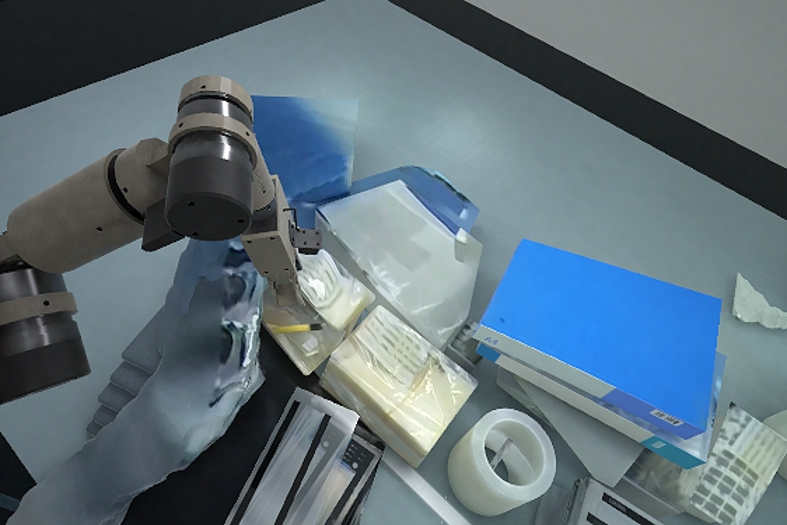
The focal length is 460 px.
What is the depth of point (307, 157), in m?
0.884
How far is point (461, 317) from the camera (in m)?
0.754
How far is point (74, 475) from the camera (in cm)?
55.6
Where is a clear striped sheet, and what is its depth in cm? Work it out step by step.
Position in the image: (303, 431)
Edges: (260, 453), (330, 488)
Span in pixels = √((330 - 260)² + (488 - 453)²) = 78 px
Actual span ≈ 10.8 cm
Distance from the camera = focal length × actual span / span in pixels = 460 × 10.8 / 78 = 63.7 cm
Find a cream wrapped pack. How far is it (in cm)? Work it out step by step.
Position in the image: (415, 388)
Edges: (341, 342), (447, 425)
Span in pixels = √((447 - 341)² + (425 - 342)²) = 135 px
Actual span ≈ 18.7 cm
Distance from the camera = focal length × actual span / span in pixels = 460 × 18.7 / 135 = 63.7 cm
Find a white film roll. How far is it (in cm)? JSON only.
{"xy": [481, 489], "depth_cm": 58.5}
